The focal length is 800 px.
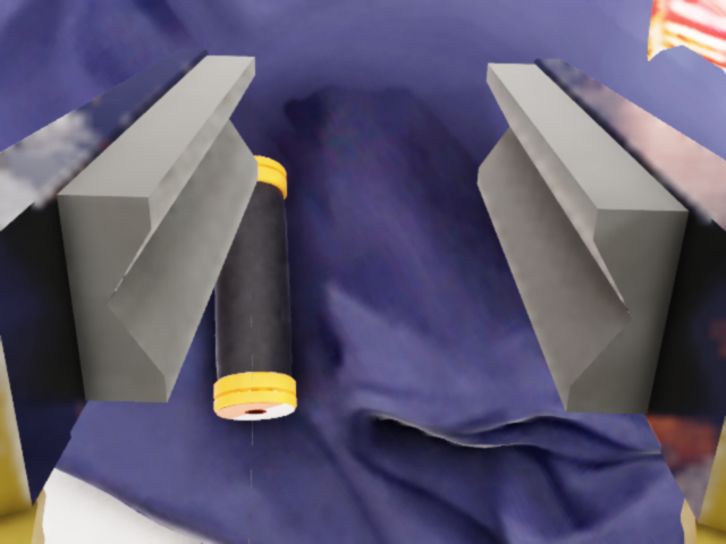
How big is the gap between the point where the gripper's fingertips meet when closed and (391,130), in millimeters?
51

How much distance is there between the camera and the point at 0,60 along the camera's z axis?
0.182 m

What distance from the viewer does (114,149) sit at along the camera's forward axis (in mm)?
78

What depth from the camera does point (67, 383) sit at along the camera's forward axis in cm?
6.9

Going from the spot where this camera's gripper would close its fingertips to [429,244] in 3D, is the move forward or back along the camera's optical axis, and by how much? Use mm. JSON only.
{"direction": "forward", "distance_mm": 35}

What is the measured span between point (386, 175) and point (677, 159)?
106mm

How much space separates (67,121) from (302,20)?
4.71 inches

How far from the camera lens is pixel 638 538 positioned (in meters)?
0.151

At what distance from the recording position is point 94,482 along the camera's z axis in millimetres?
183

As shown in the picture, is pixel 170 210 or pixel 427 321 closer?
pixel 170 210

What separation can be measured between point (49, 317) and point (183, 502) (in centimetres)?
13.0

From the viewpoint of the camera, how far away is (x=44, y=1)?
0.185 m

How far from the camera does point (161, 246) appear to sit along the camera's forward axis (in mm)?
85

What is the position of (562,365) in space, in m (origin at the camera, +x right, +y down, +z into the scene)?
(0.019, 0.009, 0.076)

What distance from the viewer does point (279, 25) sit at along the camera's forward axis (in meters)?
0.194

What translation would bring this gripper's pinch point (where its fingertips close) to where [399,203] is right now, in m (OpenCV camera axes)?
(0.007, 0.010, 0.043)

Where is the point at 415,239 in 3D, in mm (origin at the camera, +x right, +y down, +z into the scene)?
(11, -7, 169)

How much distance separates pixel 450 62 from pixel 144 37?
0.241 ft

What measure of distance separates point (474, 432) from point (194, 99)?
90 mm

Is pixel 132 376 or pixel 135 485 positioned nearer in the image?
pixel 132 376

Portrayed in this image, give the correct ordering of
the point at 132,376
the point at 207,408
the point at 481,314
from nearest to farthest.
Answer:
the point at 132,376 → the point at 481,314 → the point at 207,408

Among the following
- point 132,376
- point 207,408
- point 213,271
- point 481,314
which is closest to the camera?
point 132,376

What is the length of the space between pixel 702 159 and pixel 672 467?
0.097 ft

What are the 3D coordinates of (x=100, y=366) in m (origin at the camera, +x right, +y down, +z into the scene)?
(-0.024, 0.009, 0.072)

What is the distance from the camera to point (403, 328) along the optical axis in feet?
0.547

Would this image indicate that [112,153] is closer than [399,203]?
Yes

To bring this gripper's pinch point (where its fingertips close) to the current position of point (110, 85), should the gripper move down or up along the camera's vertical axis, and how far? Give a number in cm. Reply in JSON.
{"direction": "up", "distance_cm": 2.0}
